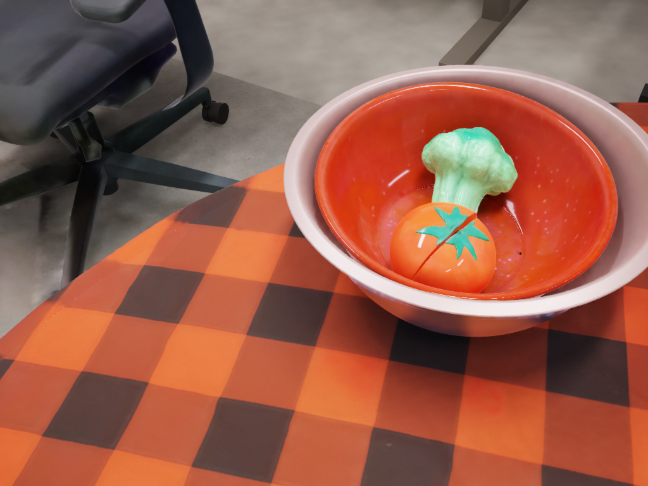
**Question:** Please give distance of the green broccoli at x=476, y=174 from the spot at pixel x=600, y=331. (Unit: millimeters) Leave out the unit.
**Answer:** 110

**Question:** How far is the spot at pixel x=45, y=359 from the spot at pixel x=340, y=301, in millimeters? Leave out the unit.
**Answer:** 170

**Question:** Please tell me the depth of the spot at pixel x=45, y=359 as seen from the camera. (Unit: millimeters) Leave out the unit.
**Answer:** 372

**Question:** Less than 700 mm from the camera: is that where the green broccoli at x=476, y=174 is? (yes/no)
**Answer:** yes

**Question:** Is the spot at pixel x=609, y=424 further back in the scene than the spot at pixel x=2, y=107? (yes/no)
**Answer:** no

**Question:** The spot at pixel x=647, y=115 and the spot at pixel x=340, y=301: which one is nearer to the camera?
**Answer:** spot at pixel x=340, y=301

